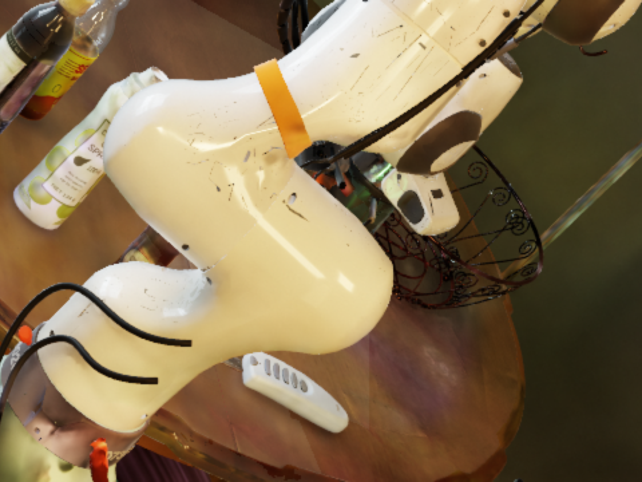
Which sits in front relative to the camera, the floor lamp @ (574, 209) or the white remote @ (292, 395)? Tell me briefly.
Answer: The white remote, by the look of it.
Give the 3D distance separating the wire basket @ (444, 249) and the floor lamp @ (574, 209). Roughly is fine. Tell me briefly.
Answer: It comes to 0.6 m.
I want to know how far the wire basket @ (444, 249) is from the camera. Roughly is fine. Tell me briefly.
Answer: Depth: 3.0 m.
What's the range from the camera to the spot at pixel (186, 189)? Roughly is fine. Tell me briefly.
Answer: Roughly 1.9 m from the viewpoint.
